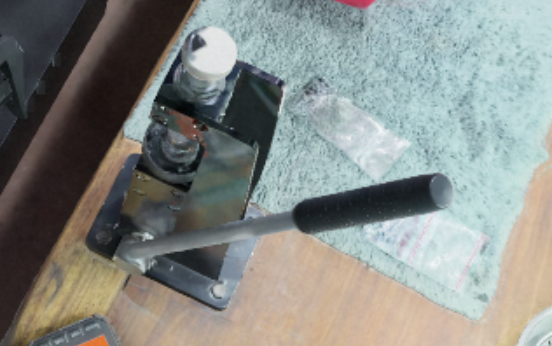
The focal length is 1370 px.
- What depth does the camera see the black lever press at pixel column 189, row 187 at?
- 1.17 m
- Please report the distance between the lens and the point at column 248, row 46.
- 1.42 m
- Which is at a greater distance from the camera, the point at column 453, row 301 or the point at column 264, row 221?
- The point at column 453, row 301
- Estimate how far from the lens the point at column 303, row 327 is.
- 1.32 m
- Compute the depth of the point at column 69, row 292 in camera coordinates.
- 1.29 m
- Give me the depth of the point at column 442, row 322.
- 1.36 m
- What depth does the camera see the point at column 163, row 70 at?
- 1.39 m
